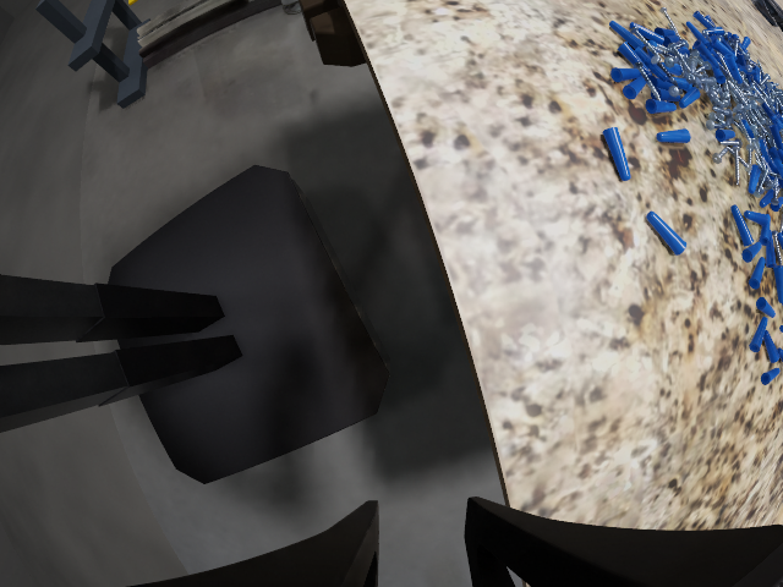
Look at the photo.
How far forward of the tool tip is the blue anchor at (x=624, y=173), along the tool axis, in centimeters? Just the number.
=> 5.3
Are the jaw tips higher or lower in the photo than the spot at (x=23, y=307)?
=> lower
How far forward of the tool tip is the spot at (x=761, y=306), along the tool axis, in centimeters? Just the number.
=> 5.4
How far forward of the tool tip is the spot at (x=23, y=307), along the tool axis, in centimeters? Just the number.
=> 11.7
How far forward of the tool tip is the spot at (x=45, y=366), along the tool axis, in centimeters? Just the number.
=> 12.7
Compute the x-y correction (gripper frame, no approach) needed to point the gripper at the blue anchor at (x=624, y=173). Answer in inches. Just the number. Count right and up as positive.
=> [4.3, 4.9]
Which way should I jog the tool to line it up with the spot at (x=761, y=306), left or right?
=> right
